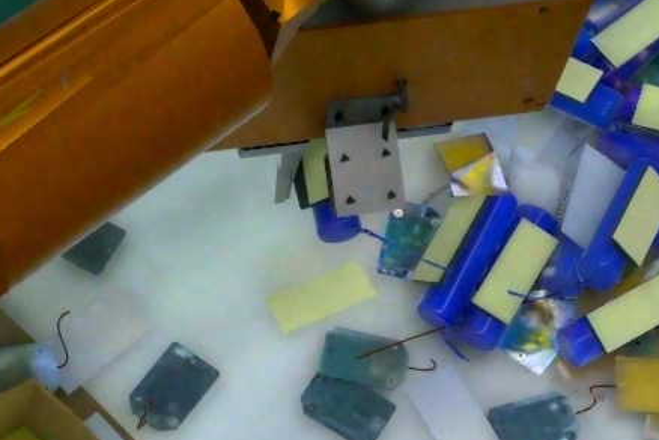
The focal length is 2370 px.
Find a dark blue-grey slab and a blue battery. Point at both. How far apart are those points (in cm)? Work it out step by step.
Dark blue-grey slab: at (160, 386), depth ~ 98.1 cm
Blue battery: at (349, 228), depth ~ 96.1 cm
Difference across the image ~ 10.3 cm
Depth difference = 98.1 - 96.1 = 2.0 cm
Straight-line distance = sqrt(difference across the image**2 + depth difference**2) = sqrt(10.3**2 + 2.0**2) = 10.5 cm
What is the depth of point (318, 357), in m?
1.002
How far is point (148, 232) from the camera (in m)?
1.014
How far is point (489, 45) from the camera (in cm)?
86.3
